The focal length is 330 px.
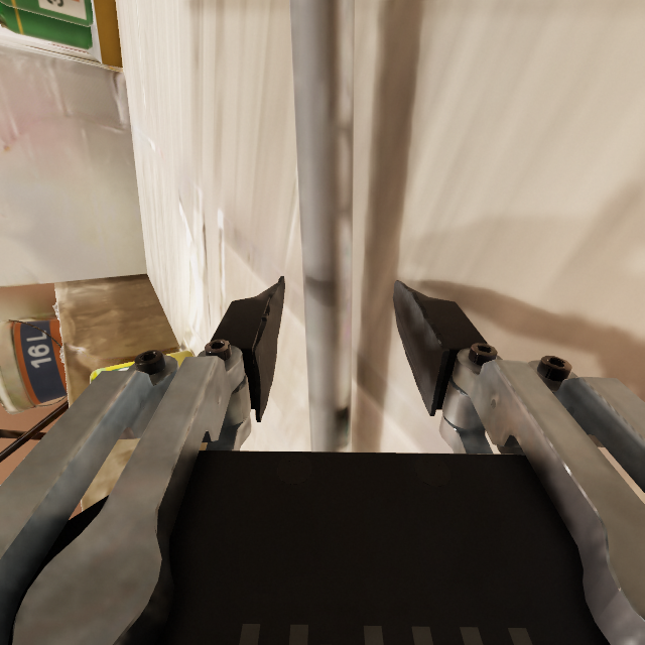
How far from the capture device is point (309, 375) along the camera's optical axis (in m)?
0.155

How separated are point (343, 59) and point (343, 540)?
0.133 meters

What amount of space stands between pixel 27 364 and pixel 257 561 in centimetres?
131.0

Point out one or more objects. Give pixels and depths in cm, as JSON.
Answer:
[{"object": "shallow cardboard tray", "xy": [100, 34], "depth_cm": 49.7}, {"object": "long gray pipe", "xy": [316, 41], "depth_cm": 10.5}]

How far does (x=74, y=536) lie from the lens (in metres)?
0.038

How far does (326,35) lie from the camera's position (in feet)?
0.342

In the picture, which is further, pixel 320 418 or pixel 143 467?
pixel 320 418

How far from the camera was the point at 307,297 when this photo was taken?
0.459 ft

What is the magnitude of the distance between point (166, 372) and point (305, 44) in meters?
0.111

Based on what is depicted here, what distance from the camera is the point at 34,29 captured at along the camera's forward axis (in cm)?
50.8

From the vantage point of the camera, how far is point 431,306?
95 mm

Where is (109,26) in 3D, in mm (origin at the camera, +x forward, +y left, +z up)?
(498, 325, 451)

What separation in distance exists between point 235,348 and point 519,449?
6.7 cm

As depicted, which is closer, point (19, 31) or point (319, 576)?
point (319, 576)

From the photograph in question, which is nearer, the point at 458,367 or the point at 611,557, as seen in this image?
the point at 611,557

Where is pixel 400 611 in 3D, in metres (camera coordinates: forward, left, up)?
(0.032, -0.008, -0.029)

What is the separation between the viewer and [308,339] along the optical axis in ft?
0.484

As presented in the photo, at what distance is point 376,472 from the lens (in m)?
0.046
